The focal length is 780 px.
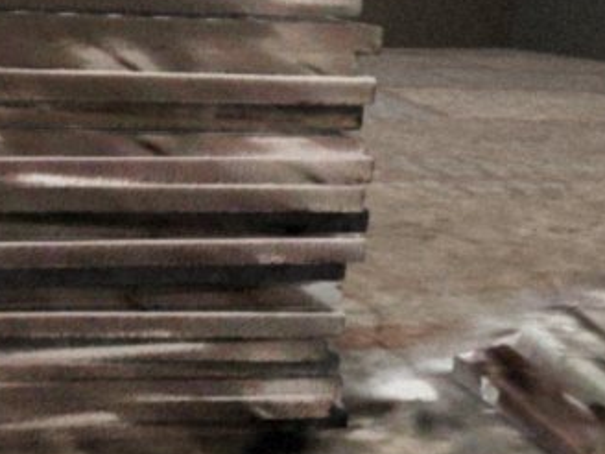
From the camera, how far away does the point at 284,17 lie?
665 mm

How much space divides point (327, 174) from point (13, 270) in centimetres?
21.0

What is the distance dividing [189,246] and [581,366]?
345mm

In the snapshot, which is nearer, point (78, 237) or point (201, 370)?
point (78, 237)

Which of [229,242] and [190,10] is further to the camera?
[229,242]

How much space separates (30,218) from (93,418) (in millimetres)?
150

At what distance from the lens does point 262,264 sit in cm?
52.2

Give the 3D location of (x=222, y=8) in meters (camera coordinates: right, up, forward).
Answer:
(-0.047, 0.126, 0.453)

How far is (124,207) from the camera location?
0.473 m

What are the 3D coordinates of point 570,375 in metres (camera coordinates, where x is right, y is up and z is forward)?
(0.208, -0.118, 0.651)

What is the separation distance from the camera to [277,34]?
18.56 inches

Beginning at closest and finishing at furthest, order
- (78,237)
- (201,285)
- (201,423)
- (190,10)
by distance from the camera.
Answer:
1. (190,10)
2. (78,237)
3. (201,285)
4. (201,423)

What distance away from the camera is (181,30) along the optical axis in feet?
1.499

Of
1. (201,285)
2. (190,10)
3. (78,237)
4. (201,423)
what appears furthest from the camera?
(201,423)

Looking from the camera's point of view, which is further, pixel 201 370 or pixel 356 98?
pixel 201 370

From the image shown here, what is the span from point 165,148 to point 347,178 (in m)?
0.121

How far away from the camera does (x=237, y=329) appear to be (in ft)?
1.695

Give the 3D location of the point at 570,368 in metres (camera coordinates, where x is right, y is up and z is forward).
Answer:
(0.208, -0.112, 0.652)

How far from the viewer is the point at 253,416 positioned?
1.797ft

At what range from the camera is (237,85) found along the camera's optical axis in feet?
1.543

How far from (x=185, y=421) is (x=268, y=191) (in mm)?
178

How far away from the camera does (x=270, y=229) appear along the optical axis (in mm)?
516

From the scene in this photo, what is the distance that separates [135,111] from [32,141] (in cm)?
6.5
